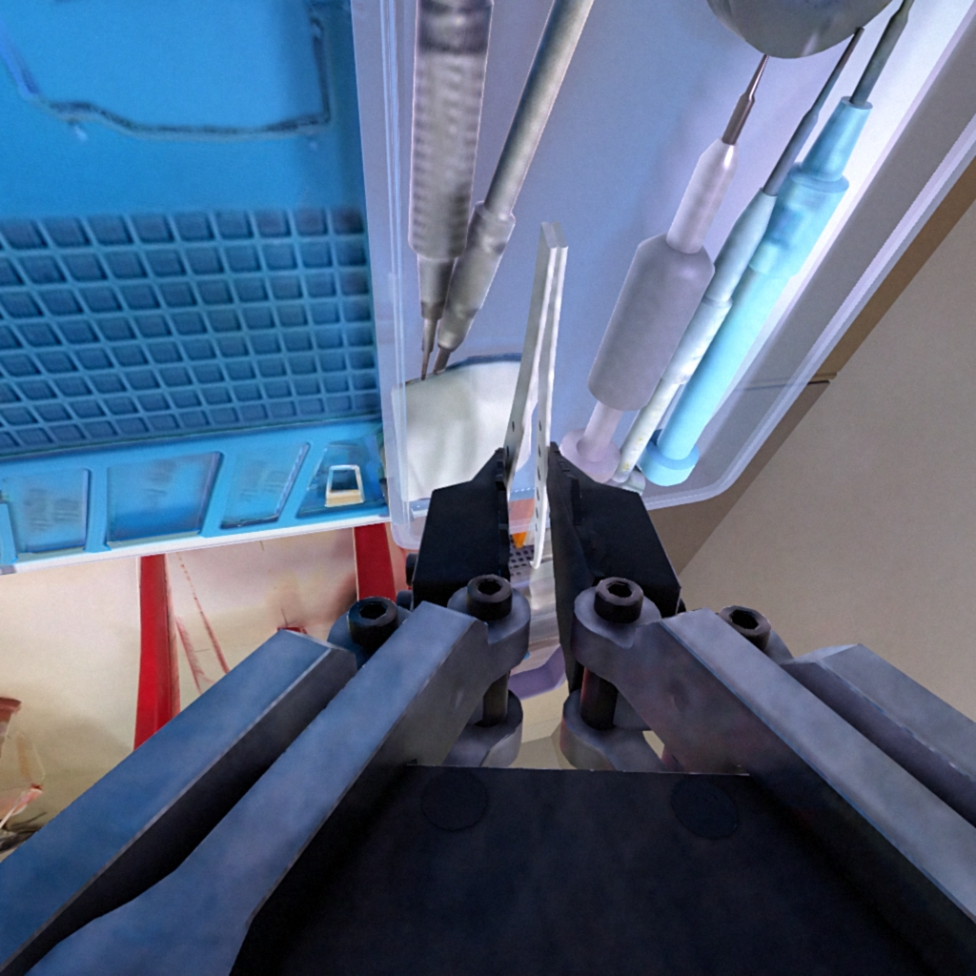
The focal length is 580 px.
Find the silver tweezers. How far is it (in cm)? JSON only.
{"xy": [543, 318], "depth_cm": 9.4}
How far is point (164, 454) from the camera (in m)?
0.167
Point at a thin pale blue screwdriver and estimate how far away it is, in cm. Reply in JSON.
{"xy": [754, 230], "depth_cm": 12.5}
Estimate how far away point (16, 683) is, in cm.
108.2
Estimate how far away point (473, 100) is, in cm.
9.2
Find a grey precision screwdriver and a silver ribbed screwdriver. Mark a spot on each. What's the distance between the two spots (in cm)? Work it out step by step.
Grey precision screwdriver: pixel (647, 334), depth: about 13.6 cm
Silver ribbed screwdriver: pixel (440, 161), depth: about 9.8 cm
Gap across the image: about 4.9 cm
Depth gap = 13.6 - 9.8 = 3.8 cm
Total distance = sqrt(gap across the image^2 + depth gap^2) = sqrt(4.9^2 + 3.8^2) = 6.2 cm
